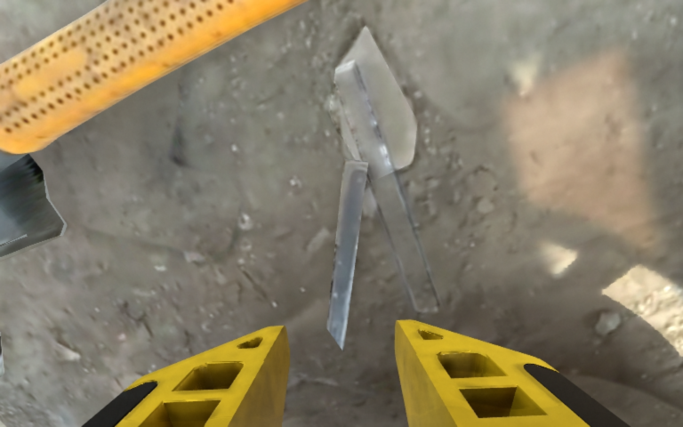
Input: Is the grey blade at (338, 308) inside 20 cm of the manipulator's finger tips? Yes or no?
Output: yes
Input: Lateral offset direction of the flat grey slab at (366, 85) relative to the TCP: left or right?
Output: right
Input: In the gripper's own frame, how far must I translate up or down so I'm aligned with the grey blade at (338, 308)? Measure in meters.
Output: down: 0.046
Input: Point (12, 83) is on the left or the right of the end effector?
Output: left
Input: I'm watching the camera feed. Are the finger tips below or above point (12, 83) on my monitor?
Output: below
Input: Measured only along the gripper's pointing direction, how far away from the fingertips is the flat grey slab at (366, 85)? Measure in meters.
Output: 0.077
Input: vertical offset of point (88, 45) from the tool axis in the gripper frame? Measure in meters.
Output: up: 0.082
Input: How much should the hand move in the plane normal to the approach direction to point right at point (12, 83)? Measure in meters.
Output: left: 0.124, up: 0.070
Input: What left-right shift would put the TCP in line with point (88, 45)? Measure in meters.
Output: left: 0.092
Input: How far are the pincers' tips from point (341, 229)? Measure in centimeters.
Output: 6.9
